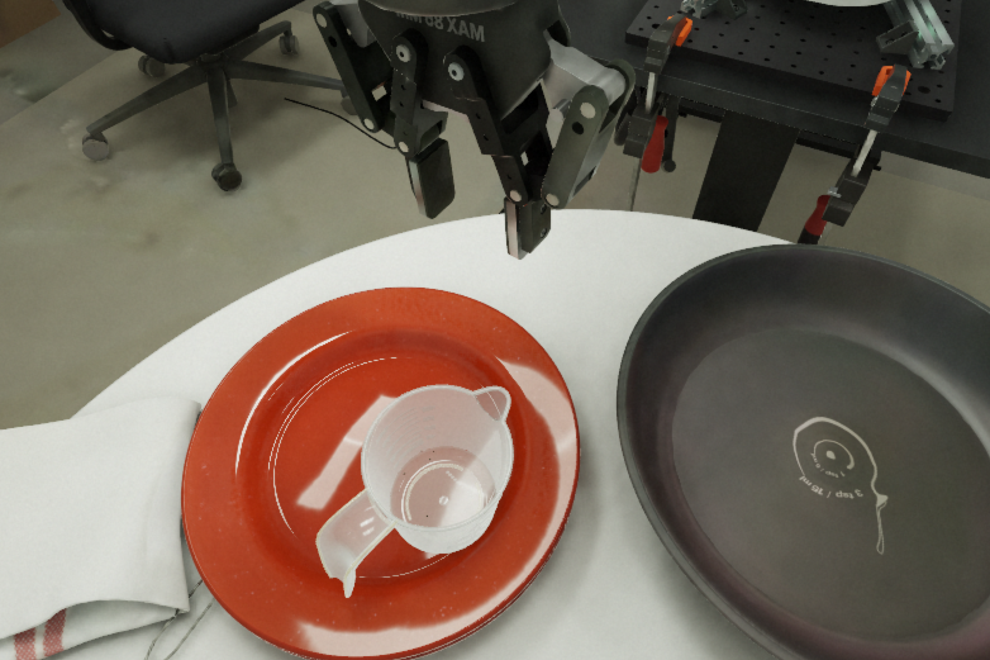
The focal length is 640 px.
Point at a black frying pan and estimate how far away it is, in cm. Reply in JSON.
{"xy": [817, 393], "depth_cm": 48.2}
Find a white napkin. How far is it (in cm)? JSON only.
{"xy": [105, 499], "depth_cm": 40.7}
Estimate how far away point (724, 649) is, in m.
0.379
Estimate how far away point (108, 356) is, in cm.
136.3
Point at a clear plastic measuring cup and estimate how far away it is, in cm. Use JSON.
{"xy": [458, 485], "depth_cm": 42.4}
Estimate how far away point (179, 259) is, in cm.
153.8
